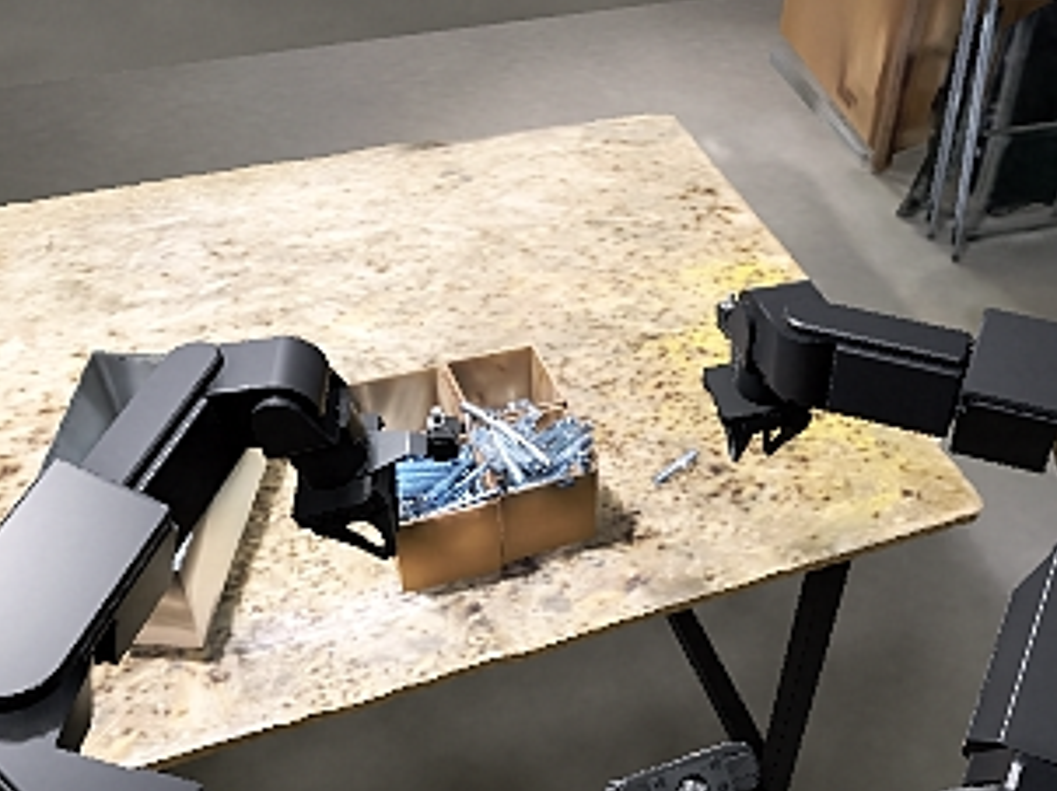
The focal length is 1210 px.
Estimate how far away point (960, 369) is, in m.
0.938
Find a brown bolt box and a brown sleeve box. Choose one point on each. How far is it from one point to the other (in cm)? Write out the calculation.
Brown bolt box: at (470, 547), depth ≈ 130.5 cm
Brown sleeve box: at (547, 519), depth ≈ 133.4 cm
Gap across the image ≈ 8.6 cm
Depth gap = 133.4 - 130.5 = 2.9 cm
Straight-line distance = sqrt(gap across the image^2 + depth gap^2) = sqrt(8.6^2 + 2.9^2) = 9.1 cm
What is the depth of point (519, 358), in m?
1.449
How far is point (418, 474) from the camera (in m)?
1.264
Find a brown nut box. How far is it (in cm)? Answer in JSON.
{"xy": [463, 376], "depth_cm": 143.3}
